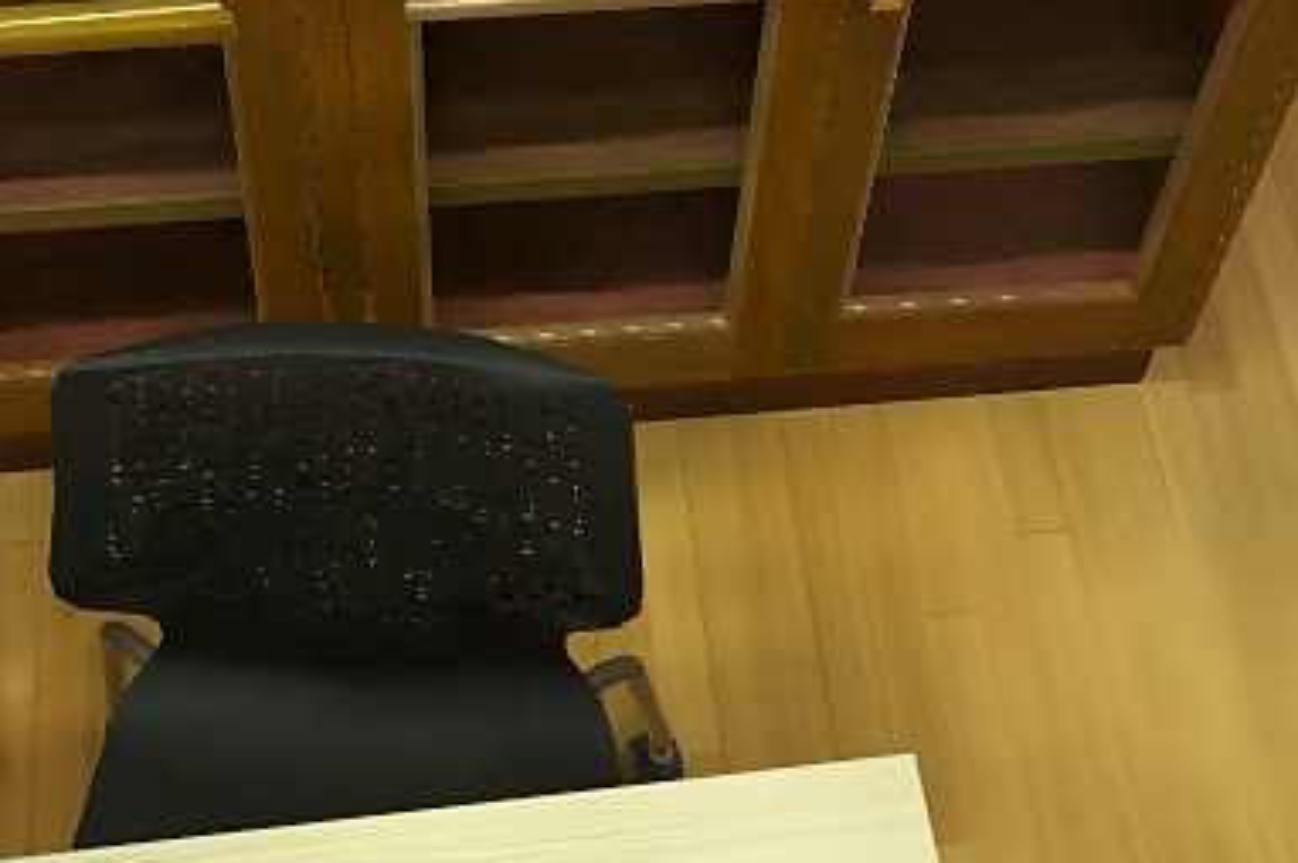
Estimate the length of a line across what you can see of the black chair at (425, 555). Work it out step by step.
True size: about 45.7 cm
Opposite edges: (61, 598), (638, 530)
Apparent size = sqrt((638 - 61)^2 + (598 - 530)^2) = 581 px
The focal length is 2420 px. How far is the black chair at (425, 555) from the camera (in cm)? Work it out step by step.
Depth = focal length * true size / apparent size = 2420 * 45.7 / 581 = 190.4 cm
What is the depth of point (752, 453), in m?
2.66
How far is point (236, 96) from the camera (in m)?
2.12
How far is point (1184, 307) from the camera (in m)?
2.55
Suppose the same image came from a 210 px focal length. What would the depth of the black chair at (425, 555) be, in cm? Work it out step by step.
Depth = focal length * true size / apparent size = 210 * 45.7 / 581 = 16.5 cm
